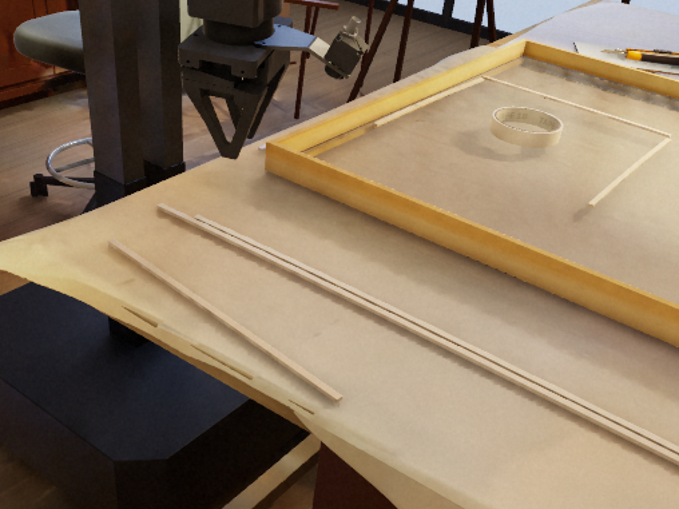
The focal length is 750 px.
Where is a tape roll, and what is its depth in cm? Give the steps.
Position in the image: (536, 116)
Edges: (492, 118), (559, 135)
Size in the image = √((559 − 492)² + (135 − 118)²) = 69 px
Real size ≈ 7.8 cm
Depth = focal length × real size ÷ size in the image = 750 × 7.8 ÷ 69 = 84.8 cm
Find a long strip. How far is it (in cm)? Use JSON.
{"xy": [484, 365], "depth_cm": 53.6}
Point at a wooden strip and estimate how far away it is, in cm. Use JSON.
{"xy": [286, 361], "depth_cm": 52.0}
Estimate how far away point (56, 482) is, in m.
1.45
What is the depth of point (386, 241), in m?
0.67
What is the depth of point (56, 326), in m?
1.52
